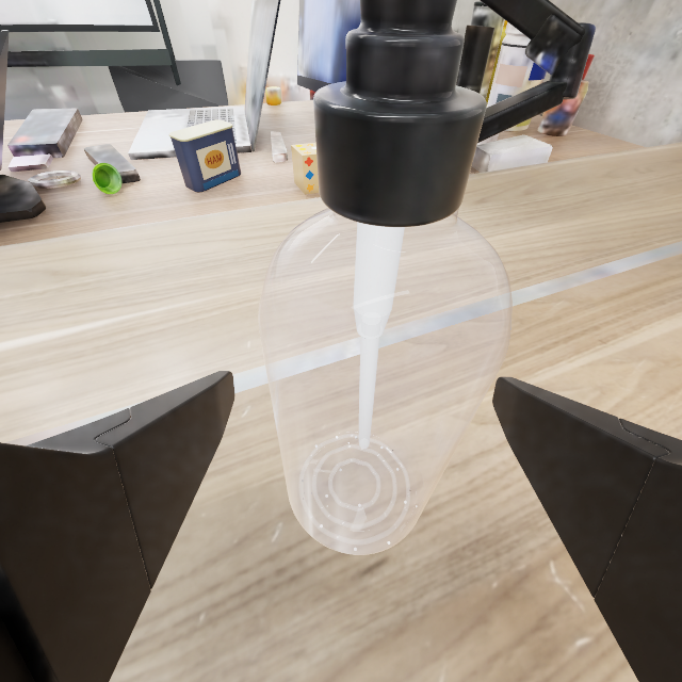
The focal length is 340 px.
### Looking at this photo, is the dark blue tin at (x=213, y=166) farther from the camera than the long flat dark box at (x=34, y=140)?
No.

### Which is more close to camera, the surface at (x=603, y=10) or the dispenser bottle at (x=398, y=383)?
dispenser bottle at (x=398, y=383)

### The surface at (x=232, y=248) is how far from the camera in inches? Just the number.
13.9

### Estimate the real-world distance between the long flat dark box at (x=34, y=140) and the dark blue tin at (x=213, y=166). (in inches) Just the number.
15.9

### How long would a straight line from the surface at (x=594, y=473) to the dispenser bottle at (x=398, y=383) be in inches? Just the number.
1.8

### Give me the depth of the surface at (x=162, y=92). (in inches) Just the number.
59.2

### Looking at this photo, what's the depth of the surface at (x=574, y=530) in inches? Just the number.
3.1

